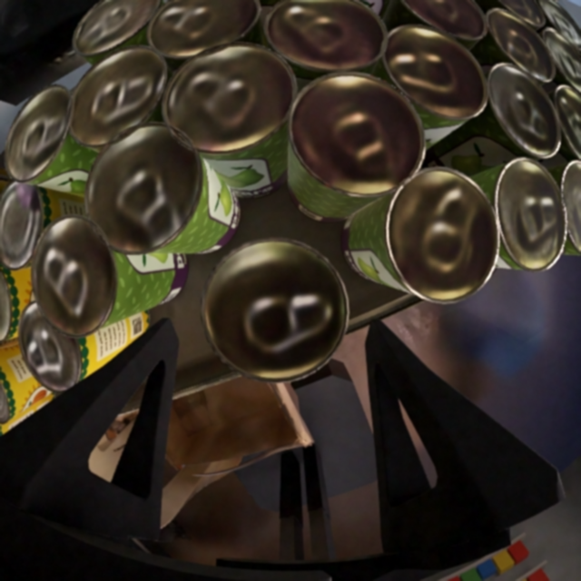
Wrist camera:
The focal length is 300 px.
depth check: the green can @ (162, 208) vs the brown cardboard box @ (270, 418), which is farther
Answer:
The brown cardboard box
Tell me the distance from the viewpoint to pixel (67, 132). (Unit: inches)
Answer:
3.9 inches
I'd like to know the distance between the green can @ (162, 208) and the brown cardboard box @ (270, 418). (Unit: inches)
Answer:
29.0 inches
What's the range from the camera to pixel (420, 270)? (Unit: inches)
Answer:
4.4 inches
dist pixel (116, 483) to pixel (67, 132)? (Unit: inches)
Answer:
6.0 inches
Let me know the depth of pixel (301, 29). (Unit: inches)
Answer:
3.8 inches
Could you estimate how far pixel (408, 403) is from the camera? (Unit: inches)
Answer:
2.6 inches
pixel (177, 455) further from lens than pixel (247, 328)
Answer:
Yes
